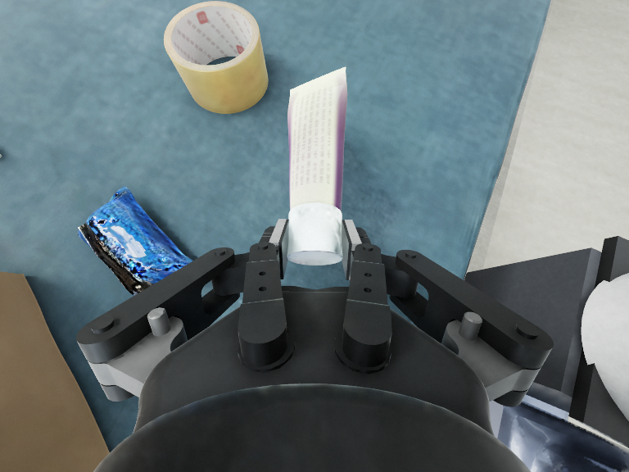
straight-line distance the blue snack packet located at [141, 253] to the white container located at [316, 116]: 17.3 centimeters.
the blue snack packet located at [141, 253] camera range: 19.6 centimeters.
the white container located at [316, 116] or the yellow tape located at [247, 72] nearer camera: The white container.
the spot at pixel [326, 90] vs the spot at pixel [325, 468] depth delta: 16.3 centimeters.
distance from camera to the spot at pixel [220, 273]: 10.4 centimeters.
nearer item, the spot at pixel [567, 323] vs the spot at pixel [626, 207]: The spot at pixel [567, 323].
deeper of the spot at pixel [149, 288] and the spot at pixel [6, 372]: The spot at pixel [6, 372].
